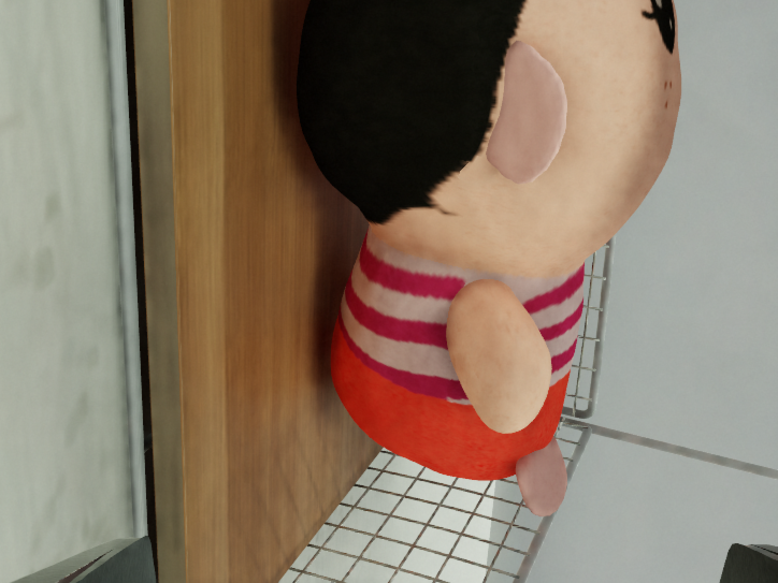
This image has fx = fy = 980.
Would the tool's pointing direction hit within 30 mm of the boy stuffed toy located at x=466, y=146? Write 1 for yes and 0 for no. 1
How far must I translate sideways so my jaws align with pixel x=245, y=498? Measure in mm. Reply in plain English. From here, 43 mm to the left.
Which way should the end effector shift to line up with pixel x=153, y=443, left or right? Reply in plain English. Going by the photo, left.
